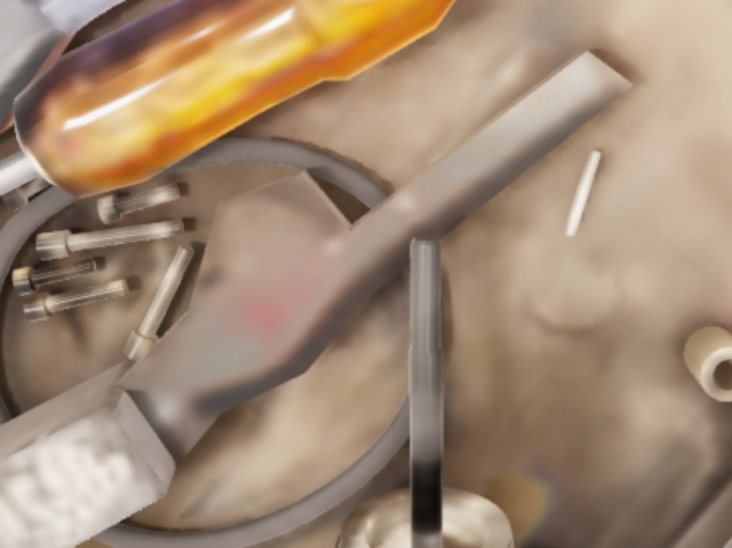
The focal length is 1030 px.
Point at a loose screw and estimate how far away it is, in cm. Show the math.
Position in the image: (49, 246)
Edge pixels: (35, 247), (183, 226)
Size in the image = sqrt((183 - 35)^2 + (247 - 226)^2) = 149 px
True size: about 3.1 cm
Distance from the camera = focal length * true size / size in the image = 1030 * 3.1 / 149 = 21.4 cm
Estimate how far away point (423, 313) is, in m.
0.199
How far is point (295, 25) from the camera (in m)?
0.187
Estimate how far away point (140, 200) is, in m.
0.217
